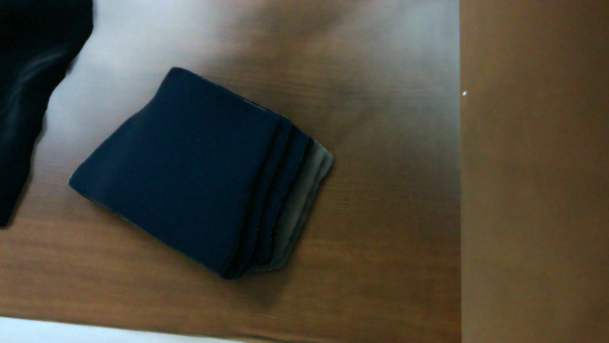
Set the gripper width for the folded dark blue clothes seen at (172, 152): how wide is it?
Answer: 28.7 centimetres.
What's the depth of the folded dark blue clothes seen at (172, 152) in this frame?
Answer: 52.9 centimetres.
